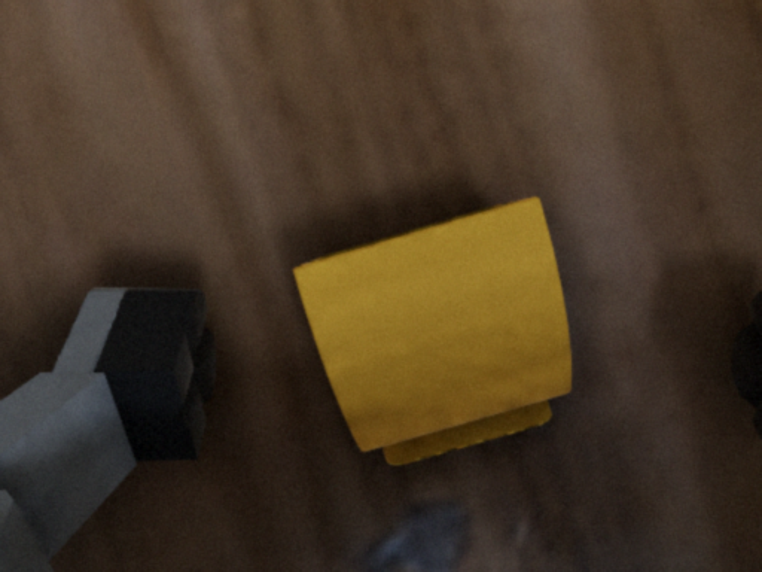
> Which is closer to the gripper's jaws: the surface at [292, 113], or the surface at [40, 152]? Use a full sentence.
Between the surface at [292, 113] and the surface at [40, 152], my fingertips are closest to the surface at [292, 113].
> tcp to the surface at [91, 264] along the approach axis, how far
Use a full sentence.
The along-axis distance from the fingertips to the surface at [91, 264] works out to 1.7 cm.
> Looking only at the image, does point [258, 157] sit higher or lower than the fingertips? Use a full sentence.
In the image, point [258, 157] appears higher than the fingertips.
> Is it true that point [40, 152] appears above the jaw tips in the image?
Yes.
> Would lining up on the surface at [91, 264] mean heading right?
No
